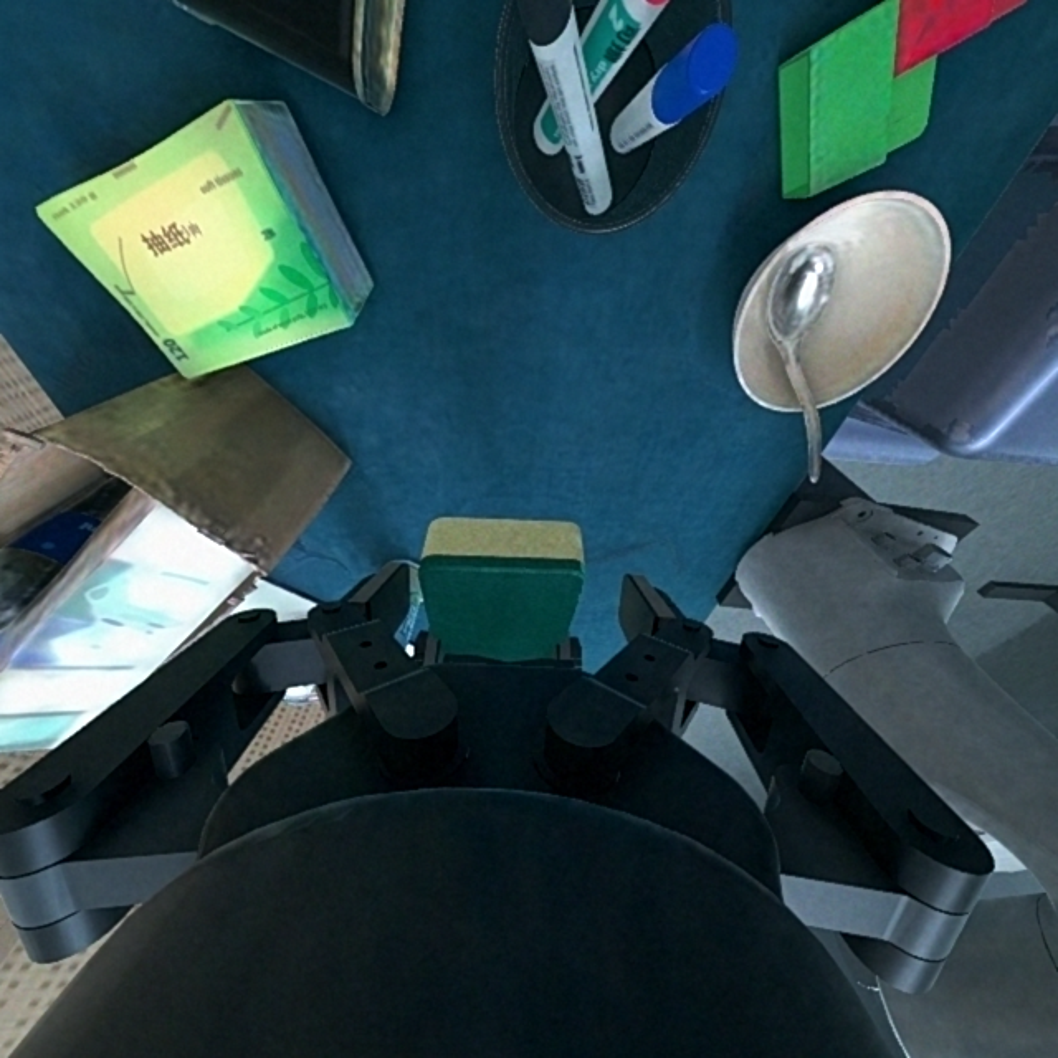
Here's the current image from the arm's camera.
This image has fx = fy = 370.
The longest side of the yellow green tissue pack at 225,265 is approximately 0.14 meters.
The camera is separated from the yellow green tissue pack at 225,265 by 0.22 meters.
